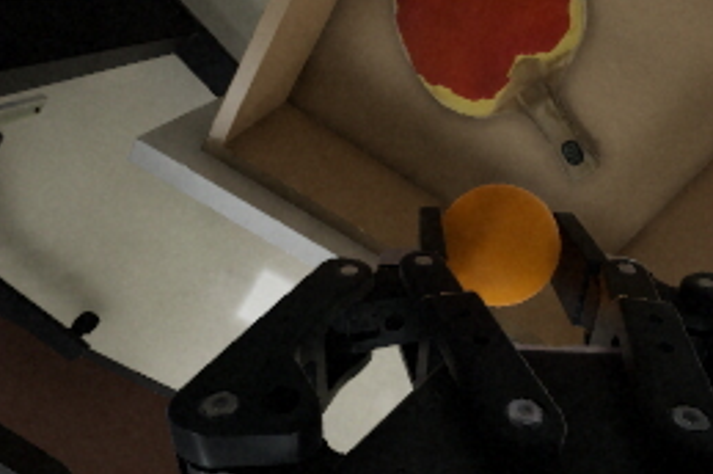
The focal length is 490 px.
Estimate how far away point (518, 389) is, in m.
0.079
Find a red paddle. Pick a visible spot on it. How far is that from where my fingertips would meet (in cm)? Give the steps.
Where the fingertips would meet: at (492, 234), depth ≈ 17.3 cm
Red paddle: at (518, 34), depth ≈ 42.3 cm
Forward = object depth - fingertip depth = 42.3 - 17.3 = 25.0 cm
Right of the fingertips ≈ 6.3 cm
Down from the fingertips ≈ -17.6 cm
Total distance = sqrt(forward^2 + right^2 + down^2) = sqrt(25.0^2 + 6.3^2 + (-17.6)^2) = 31.2 cm
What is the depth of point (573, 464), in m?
0.075
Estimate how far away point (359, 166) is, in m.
0.461
